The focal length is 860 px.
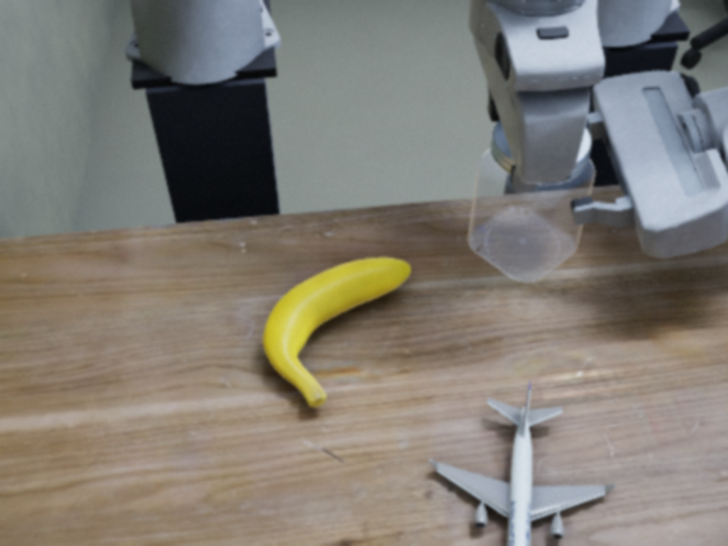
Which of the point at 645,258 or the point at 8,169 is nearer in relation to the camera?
the point at 645,258

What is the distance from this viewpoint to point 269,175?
112.0 centimetres

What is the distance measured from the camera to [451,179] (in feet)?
7.20

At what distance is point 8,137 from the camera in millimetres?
1704

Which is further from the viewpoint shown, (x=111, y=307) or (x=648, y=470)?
(x=111, y=307)

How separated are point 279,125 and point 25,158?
2.476 ft

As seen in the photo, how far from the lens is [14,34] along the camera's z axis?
1.79 meters

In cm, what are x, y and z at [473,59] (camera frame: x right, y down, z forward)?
(32.2, -62.4, 254.3)

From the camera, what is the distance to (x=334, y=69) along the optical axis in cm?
252.0

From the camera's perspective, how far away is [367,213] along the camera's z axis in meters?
0.86

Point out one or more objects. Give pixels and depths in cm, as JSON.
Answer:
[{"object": "yellow banana", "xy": [293, 316], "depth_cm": 72.9}, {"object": "white toy airplane", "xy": [524, 504], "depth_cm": 62.6}]

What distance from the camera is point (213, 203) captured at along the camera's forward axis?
1.14 m

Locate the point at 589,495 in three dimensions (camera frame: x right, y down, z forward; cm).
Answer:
(16.7, 16.5, 64.6)

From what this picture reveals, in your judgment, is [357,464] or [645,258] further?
[645,258]

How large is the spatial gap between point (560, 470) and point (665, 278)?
23.4 cm

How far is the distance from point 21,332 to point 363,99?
5.807ft

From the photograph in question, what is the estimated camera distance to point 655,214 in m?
0.69

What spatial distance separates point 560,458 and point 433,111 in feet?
5.92
